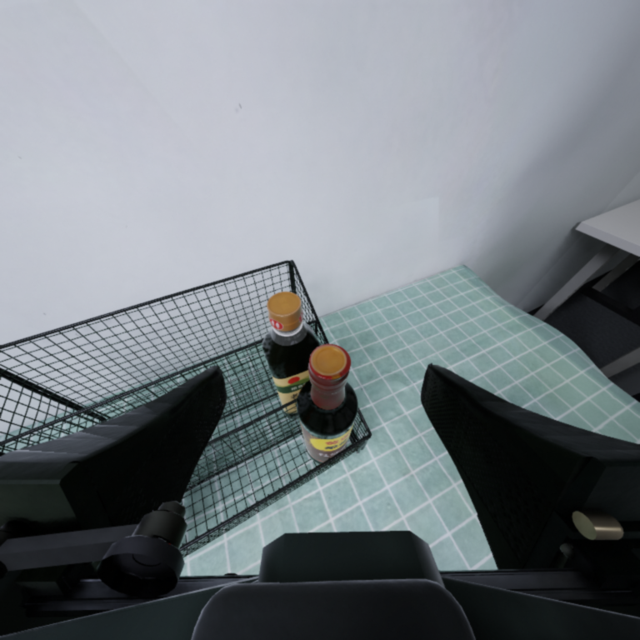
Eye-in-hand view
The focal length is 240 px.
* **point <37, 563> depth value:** 4.3 cm
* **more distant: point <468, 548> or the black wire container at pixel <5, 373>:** Point <468, 548>
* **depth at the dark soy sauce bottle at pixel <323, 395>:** 19.5 cm
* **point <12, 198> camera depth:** 23.0 cm
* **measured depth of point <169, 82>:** 22.4 cm
